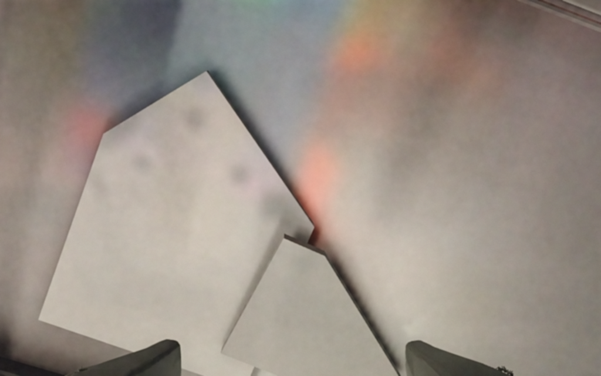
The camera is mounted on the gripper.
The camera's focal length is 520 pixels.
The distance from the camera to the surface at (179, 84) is 6 inches.
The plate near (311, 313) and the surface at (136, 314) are 2 inches apart.
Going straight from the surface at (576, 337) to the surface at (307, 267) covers 4 inches.
